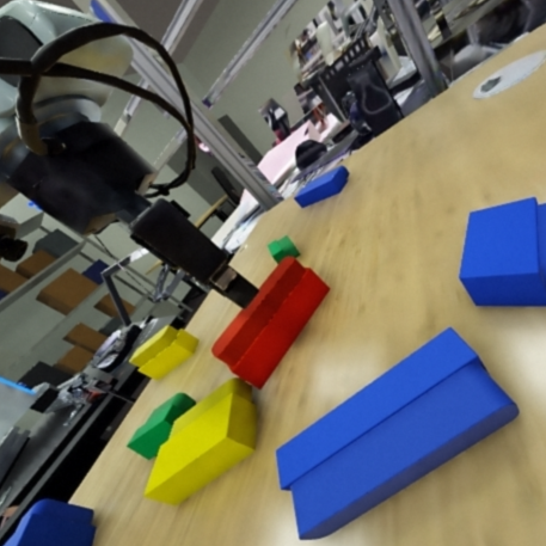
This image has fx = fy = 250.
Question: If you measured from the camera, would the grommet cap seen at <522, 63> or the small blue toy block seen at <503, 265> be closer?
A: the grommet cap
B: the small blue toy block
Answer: B

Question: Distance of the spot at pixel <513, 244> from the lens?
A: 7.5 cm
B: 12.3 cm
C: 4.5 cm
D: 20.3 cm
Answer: B

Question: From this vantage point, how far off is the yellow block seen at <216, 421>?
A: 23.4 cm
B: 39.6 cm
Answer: A

